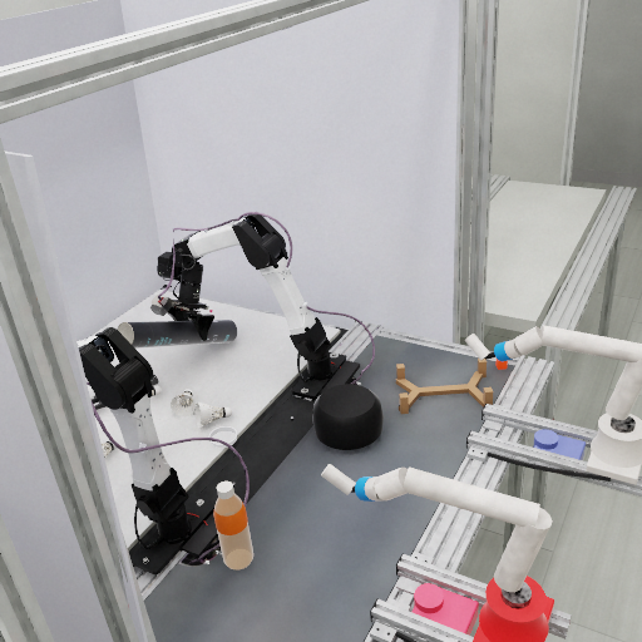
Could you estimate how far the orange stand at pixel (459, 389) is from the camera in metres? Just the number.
1.81

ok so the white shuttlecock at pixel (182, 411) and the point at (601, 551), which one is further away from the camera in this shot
point at (601, 551)

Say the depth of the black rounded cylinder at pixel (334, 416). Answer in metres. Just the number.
1.63

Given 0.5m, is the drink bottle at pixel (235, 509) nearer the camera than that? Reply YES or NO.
NO

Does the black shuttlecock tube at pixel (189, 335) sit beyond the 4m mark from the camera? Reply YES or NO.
NO

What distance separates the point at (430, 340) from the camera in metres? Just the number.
2.04

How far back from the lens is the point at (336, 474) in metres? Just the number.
1.22

